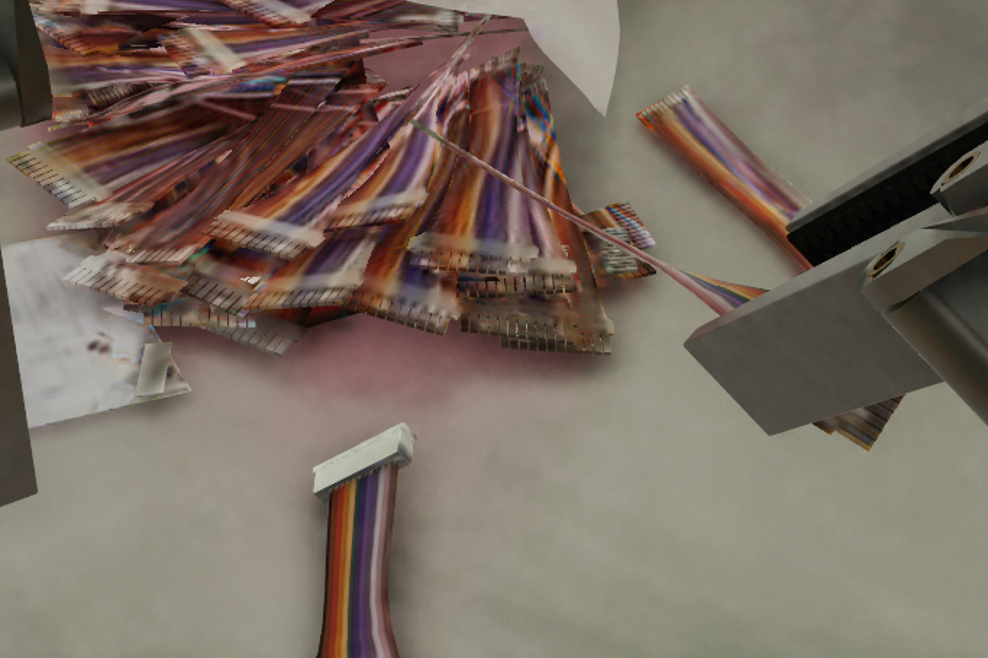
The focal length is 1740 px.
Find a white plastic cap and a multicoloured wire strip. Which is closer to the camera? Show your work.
White plastic cap: at (396, 447), depth ≈ 34.0 cm
Multicoloured wire strip: at (720, 302), depth ≈ 30.3 cm
Compare the depths: 30.3 < 34.0
Closer to the camera: multicoloured wire strip
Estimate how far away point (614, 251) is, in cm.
42.2
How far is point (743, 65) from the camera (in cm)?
52.7
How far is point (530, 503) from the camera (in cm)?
35.5
